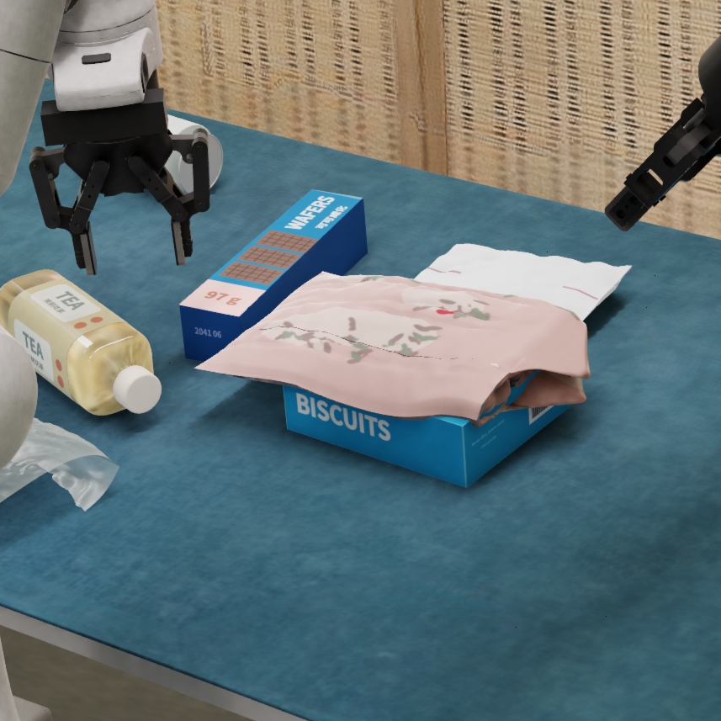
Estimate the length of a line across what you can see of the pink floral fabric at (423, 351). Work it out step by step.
True size ≈ 26.2 cm
Endpoints: (255, 324), (587, 378)
Size in the image = √((587 - 255)² + (378 - 324)²) = 336 px
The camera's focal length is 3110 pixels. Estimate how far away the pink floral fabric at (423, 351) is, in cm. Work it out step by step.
Depth = focal length · true size / size in the image = 3110 · 26.2 / 336 = 242.5 cm
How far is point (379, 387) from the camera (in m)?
2.298
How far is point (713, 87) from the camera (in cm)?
203.8
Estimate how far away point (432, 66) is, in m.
3.145
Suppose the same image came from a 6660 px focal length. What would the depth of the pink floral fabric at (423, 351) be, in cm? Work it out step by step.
Depth = focal length · true size / size in the image = 6660 · 26.2 / 336 = 519.3 cm
